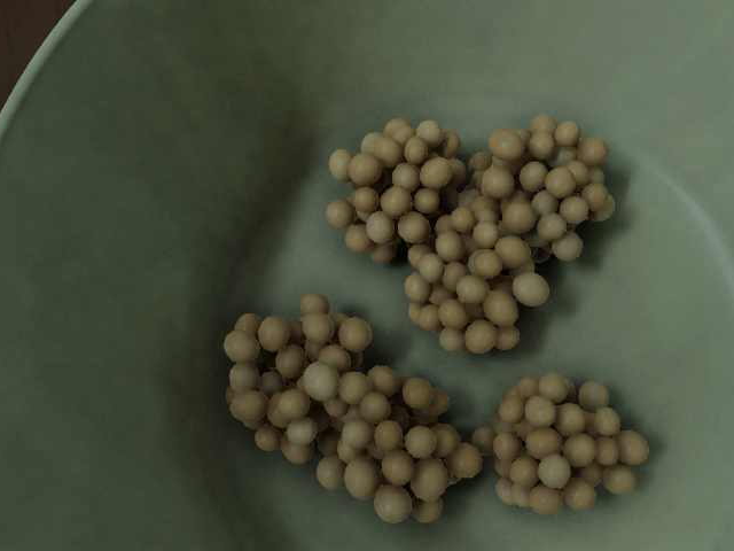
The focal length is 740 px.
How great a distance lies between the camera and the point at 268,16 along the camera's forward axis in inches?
5.55

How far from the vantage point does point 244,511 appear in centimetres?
15.0

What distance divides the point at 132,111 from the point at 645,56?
10.5 centimetres

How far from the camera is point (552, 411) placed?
5.39 inches

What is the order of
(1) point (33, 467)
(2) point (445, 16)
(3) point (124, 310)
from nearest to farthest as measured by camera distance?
1. (1) point (33, 467)
2. (3) point (124, 310)
3. (2) point (445, 16)

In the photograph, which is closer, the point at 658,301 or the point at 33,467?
the point at 33,467

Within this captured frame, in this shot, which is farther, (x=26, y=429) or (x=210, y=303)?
(x=210, y=303)

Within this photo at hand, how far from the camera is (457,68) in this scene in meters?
0.168

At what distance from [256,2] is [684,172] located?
101 mm

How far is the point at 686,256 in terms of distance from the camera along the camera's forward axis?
0.551ft

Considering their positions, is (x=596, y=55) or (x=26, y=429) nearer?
(x=26, y=429)

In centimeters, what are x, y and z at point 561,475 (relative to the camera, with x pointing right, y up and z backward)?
(3.4, -3.5, -13.1)

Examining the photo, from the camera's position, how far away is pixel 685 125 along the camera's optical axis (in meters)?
0.162

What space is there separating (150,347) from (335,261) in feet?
0.147

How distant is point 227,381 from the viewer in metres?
0.158

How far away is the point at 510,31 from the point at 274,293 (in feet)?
0.252

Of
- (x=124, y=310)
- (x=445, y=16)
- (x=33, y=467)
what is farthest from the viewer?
(x=445, y=16)

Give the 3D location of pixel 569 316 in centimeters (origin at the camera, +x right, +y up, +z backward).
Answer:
(4.4, -0.9, -16.3)

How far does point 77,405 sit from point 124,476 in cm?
1.6

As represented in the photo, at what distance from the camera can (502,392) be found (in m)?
0.158

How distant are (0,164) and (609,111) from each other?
0.127 m

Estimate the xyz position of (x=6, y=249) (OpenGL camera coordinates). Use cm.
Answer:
(-5.3, 0.4, -10.9)

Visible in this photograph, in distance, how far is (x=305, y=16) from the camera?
146 mm
